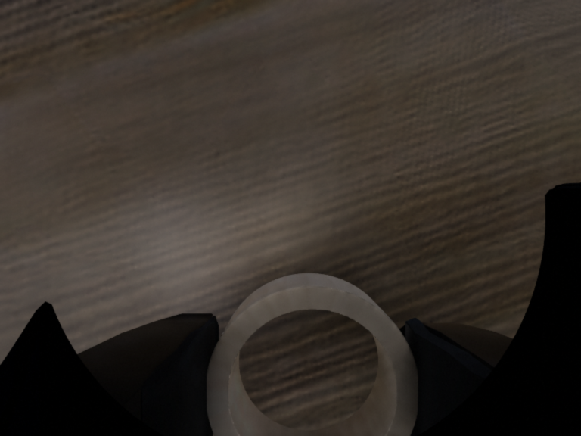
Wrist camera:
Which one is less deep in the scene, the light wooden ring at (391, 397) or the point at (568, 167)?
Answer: The light wooden ring at (391, 397).
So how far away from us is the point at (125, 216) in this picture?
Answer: 11.1 centimeters.
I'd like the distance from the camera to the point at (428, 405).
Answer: 5.9 centimeters.
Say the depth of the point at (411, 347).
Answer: 6.7 centimeters.
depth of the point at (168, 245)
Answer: 11.1 centimeters.
